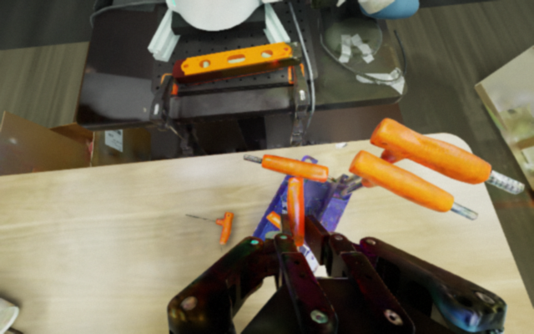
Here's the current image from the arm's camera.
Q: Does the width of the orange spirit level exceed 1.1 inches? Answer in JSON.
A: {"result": true}
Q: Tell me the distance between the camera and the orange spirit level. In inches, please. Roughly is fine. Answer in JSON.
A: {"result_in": 13}
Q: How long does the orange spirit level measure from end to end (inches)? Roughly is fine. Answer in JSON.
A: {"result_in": 9}
